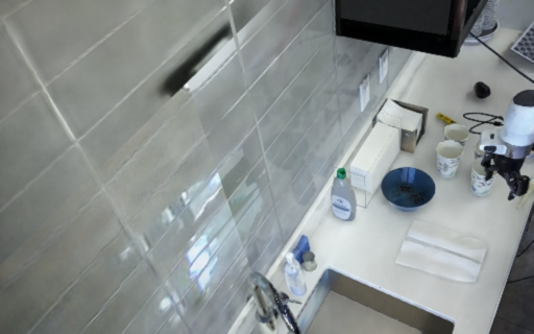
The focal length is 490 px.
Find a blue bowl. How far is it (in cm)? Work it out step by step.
Position in the image: (408, 175)
Endpoints: (391, 171), (424, 204)
Apparent size = sqrt((424 - 391)^2 + (204 - 171)^2) = 47 px
Actual size ≈ 15.7 cm
Depth = focal length * actual size / apparent size = 490 * 15.7 / 47 = 163.7 cm
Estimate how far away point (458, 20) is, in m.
1.146
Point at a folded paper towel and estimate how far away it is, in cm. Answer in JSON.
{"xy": [452, 248], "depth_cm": 153.8}
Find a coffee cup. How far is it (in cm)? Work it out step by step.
Position in the image: (452, 156)
Endpoints: (450, 139), (450, 177)
Apparent size = 177 - 139 = 38 px
Actual size ≈ 13.1 cm
Depth = focal length * actual size / apparent size = 490 * 13.1 / 38 = 168.9 cm
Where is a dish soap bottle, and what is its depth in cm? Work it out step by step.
Position in the image: (339, 207)
Endpoints: (330, 198), (355, 198)
Apparent size = 355 - 330 = 25 px
Actual size ≈ 8.5 cm
Depth = focal length * actual size / apparent size = 490 * 8.5 / 25 = 166.6 cm
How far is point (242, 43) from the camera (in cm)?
100.7
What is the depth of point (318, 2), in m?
1.235
